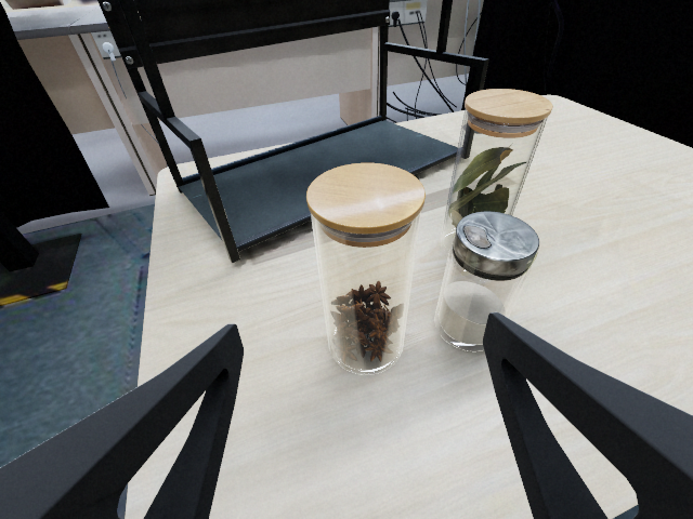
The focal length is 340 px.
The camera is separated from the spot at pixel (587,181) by 47.9 cm.
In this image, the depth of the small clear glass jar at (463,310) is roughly 26.1 cm.
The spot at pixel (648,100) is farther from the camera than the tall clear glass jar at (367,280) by 97.7 cm.
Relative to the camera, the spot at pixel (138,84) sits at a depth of 40.2 cm.
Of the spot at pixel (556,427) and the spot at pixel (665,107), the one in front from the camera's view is the spot at pixel (556,427).
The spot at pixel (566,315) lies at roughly 31.5 cm from the camera.
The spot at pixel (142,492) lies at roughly 22.6 cm from the camera.
